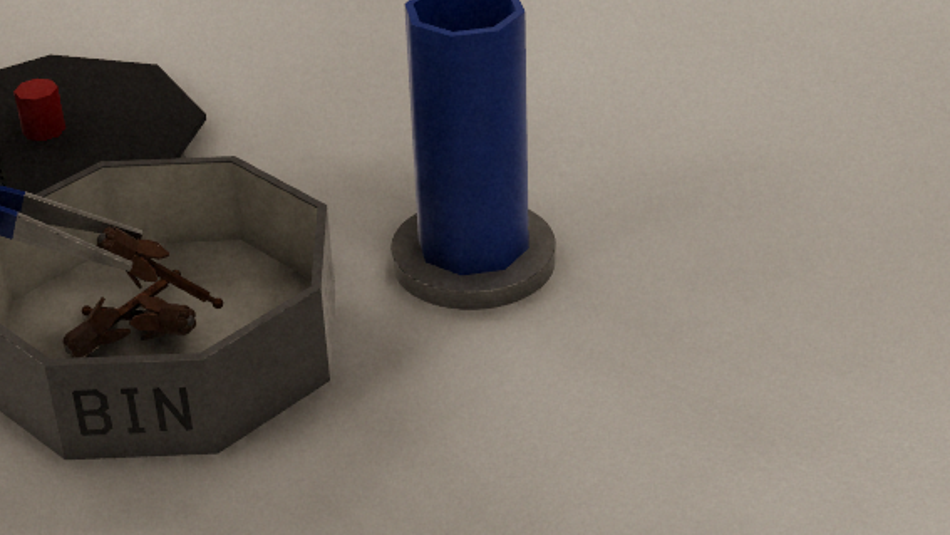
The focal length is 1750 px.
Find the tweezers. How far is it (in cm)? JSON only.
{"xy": [24, 222], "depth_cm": 66.1}
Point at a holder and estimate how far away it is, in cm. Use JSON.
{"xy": [481, 259], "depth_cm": 76.5}
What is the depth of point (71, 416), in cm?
67.9
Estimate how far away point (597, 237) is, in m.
0.81
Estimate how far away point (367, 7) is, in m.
1.00
